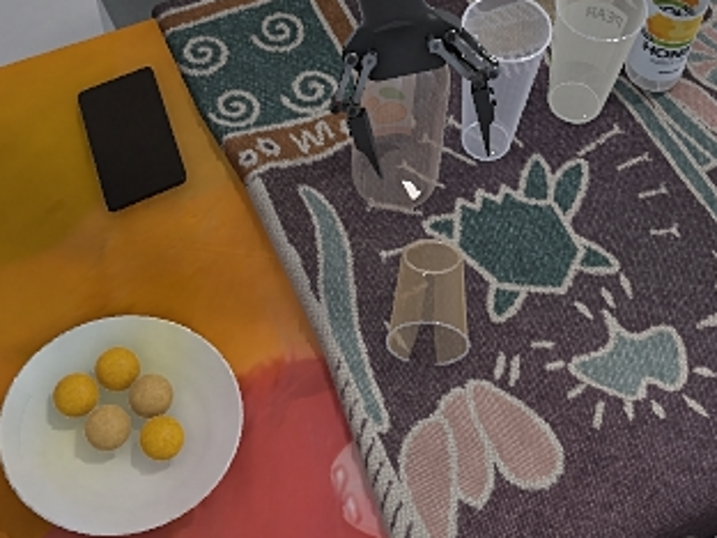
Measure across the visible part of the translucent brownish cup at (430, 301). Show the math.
Real span ≈ 6.2 cm
Edges: (395, 296), (466, 306)
Span in the image = sqrt((466 - 395)^2 + (306 - 296)^2) = 72 px
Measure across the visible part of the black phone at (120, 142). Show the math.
Real span ≈ 7.9 cm
Edges: (92, 151), (170, 126)
Span in the image = sqrt((170 - 92)^2 + (151 - 126)^2) = 82 px
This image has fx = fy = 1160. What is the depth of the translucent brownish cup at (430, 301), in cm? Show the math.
Depth = focal length * real span / span in the image = 1160 * 6.2 / 72 = 99.9 cm
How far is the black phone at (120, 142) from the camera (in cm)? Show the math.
Depth = focal length * real span / span in the image = 1160 * 7.9 / 82 = 111.8 cm
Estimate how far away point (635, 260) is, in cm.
108.9
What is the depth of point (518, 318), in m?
1.050
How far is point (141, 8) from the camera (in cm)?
182.2
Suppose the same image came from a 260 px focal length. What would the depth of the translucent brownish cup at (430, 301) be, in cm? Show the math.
Depth = focal length * real span / span in the image = 260 * 6.2 / 72 = 22.4 cm
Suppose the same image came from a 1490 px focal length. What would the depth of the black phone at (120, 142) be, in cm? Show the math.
Depth = focal length * real span / span in the image = 1490 * 7.9 / 82 = 143.5 cm
